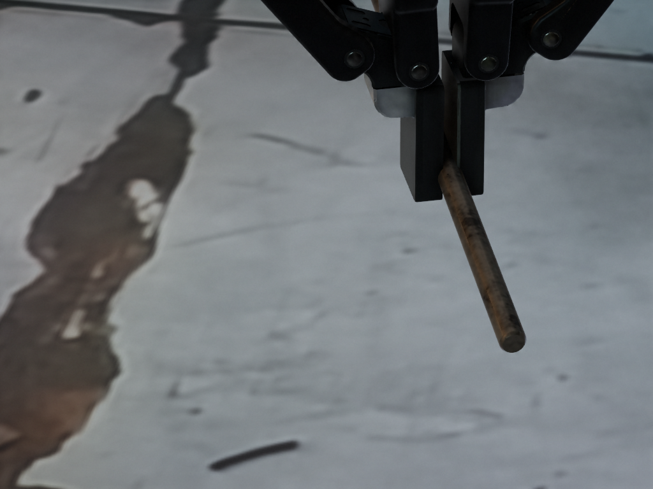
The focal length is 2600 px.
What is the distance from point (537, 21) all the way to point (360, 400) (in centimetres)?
18.1

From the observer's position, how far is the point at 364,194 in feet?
3.115

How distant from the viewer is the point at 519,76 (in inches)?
28.75

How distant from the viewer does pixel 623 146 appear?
0.972 meters

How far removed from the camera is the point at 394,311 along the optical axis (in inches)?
35.07

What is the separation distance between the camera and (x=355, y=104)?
1000 millimetres

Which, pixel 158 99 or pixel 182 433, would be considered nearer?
pixel 182 433

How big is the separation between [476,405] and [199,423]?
0.090 metres

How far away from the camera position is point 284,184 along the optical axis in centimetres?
95.6

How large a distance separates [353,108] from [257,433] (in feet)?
0.649

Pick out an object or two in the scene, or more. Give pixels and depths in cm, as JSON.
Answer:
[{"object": "long rusty rod", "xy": [478, 253], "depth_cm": 70.7}]

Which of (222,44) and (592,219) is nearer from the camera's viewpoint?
(592,219)

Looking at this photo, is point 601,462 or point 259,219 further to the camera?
point 259,219

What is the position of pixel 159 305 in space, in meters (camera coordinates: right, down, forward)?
(-0.058, 0.021, 0.896)

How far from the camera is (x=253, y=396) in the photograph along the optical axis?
0.854m

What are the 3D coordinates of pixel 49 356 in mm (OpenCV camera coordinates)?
(-93, 38, 874)

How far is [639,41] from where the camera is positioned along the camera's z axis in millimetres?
1034

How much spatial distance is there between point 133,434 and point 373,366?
8.5 centimetres
